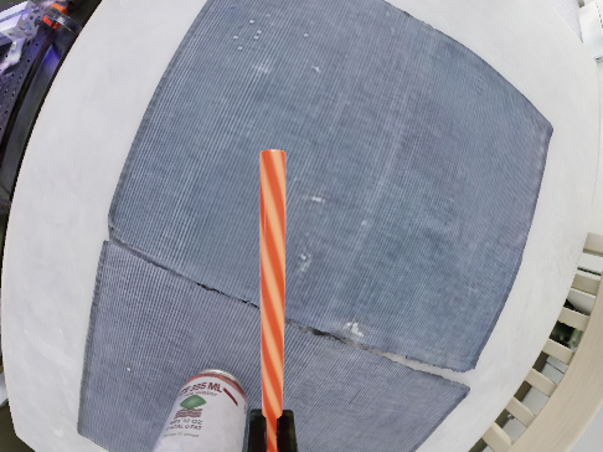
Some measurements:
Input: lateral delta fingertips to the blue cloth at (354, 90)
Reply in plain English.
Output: From here, 73mm right.
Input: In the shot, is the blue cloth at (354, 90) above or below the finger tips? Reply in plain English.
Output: The blue cloth at (354, 90) appears above the finger tips in the shot.
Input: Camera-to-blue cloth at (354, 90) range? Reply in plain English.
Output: 218mm.
